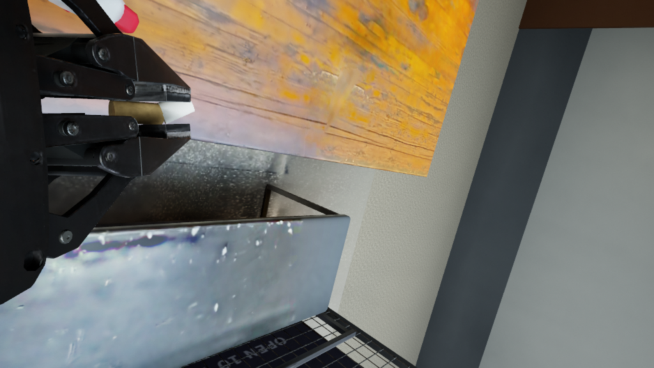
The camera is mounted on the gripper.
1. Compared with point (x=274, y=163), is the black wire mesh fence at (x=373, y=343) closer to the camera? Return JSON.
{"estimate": true}
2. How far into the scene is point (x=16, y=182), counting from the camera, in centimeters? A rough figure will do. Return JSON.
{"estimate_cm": 6}
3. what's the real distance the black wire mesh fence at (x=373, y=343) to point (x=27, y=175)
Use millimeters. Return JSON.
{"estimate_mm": 1449}
